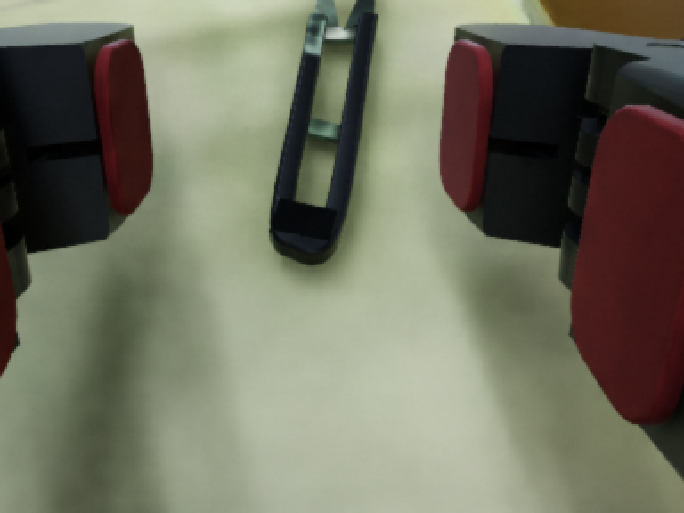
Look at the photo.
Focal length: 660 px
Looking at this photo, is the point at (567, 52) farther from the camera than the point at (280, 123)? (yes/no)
No.
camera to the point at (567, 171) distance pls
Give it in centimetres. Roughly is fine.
About 12 cm.
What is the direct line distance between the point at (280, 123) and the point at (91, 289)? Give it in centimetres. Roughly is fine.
About 8 cm.
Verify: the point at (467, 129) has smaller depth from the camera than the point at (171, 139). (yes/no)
Yes.
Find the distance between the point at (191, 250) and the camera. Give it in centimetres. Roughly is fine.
About 18 cm.
